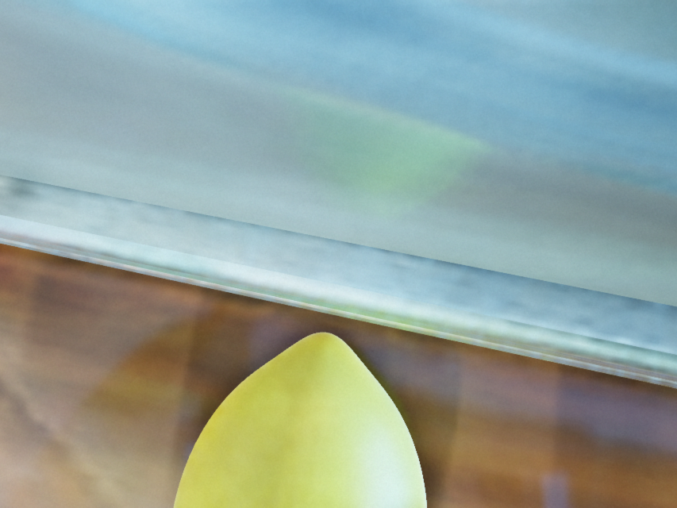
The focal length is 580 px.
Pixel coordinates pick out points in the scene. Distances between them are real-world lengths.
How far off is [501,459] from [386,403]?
0.115ft

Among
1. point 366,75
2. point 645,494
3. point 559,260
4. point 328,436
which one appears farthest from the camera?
point 645,494

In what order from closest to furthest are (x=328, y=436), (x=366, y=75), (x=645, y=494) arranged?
(x=366, y=75), (x=328, y=436), (x=645, y=494)

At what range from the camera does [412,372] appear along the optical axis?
4.62 inches

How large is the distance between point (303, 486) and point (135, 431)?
57mm

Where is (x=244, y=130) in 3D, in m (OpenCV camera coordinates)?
(-0.007, -0.009, 0.043)

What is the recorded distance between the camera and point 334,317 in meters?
0.121

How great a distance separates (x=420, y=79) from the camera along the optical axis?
0.033 meters

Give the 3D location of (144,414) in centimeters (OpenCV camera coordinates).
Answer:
(-4.1, 3.4, 12.0)

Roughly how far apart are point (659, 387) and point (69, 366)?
120 millimetres

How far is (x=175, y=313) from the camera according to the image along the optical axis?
0.124 metres

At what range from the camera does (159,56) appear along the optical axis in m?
0.033

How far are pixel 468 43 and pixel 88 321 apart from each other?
115 millimetres

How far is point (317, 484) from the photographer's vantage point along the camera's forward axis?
0.257 ft

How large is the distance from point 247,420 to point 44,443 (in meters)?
0.062

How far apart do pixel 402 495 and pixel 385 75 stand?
69mm

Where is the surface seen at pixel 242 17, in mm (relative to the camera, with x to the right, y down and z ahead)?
(-5, -12, 30)

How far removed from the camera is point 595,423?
0.370 ft

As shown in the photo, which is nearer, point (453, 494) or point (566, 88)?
point (566, 88)

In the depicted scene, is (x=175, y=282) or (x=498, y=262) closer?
(x=498, y=262)

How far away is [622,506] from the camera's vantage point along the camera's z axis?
0.110 meters

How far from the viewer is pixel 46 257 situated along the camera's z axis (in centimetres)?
12.9

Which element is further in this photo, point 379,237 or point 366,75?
point 379,237
